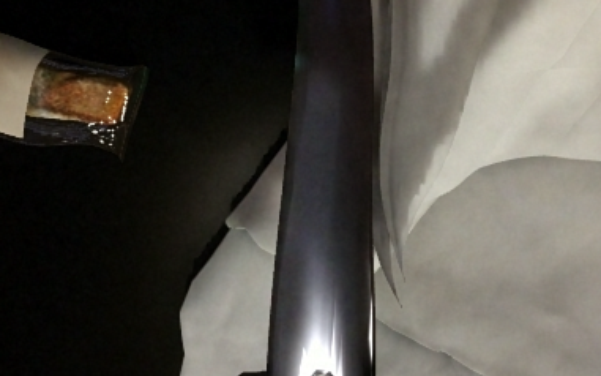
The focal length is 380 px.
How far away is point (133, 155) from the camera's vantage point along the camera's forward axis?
0.181 meters

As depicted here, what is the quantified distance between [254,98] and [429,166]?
0.107 m

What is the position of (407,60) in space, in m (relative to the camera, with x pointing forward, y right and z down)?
(0.065, 0.019, -0.024)

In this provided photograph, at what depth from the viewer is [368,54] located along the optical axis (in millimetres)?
60

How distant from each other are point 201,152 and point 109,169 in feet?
0.147

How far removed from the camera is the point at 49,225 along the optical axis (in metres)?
0.195

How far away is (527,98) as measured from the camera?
0.401 ft

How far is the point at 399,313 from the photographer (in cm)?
18.6

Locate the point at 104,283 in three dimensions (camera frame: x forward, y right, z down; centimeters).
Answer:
(20.9, -10.0, 4.4)

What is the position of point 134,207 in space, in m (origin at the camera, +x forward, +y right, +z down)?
(0.192, -0.081, 0.006)

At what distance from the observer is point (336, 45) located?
0.194 feet

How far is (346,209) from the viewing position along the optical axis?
0.066 metres

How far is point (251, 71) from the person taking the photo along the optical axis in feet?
0.547

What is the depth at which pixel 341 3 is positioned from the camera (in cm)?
5.8

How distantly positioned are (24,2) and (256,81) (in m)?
0.106
